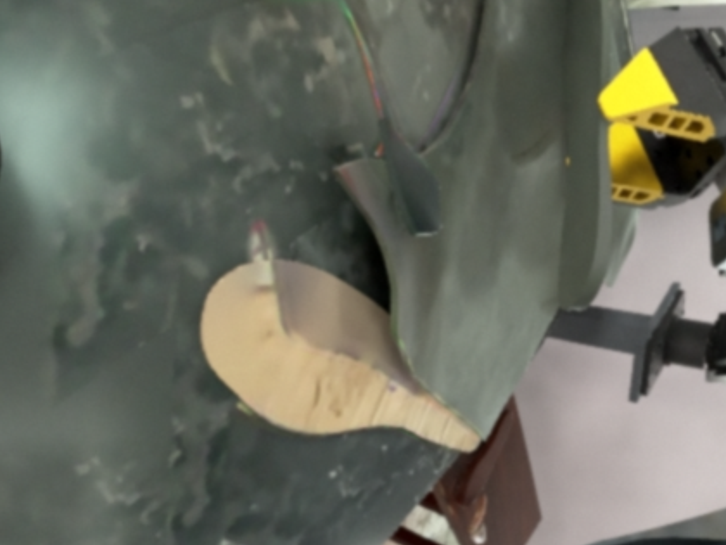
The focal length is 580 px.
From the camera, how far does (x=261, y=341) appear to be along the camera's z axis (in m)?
0.217

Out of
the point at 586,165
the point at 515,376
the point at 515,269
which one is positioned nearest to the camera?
the point at 586,165

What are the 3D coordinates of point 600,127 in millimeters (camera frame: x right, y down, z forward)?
(126, -72, 281)

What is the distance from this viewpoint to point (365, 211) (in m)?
0.215

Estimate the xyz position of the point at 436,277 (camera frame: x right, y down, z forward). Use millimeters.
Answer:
(37, 3, 288)

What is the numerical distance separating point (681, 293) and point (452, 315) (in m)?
0.613

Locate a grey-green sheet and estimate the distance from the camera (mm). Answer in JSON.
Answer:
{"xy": [500, 225], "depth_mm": 337}

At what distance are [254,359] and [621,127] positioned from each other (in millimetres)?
278

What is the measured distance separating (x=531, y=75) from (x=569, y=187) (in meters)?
0.081

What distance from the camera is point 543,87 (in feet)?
1.201

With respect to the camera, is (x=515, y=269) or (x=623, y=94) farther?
(x=515, y=269)

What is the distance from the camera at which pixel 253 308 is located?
0.211 metres

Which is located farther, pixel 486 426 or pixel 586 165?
pixel 486 426

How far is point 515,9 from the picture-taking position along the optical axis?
0.326m

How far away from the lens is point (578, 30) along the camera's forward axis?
34.8 cm

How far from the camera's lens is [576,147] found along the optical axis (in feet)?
1.061

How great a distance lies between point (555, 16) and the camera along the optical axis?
14.75 inches

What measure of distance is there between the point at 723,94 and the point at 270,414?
27.7cm
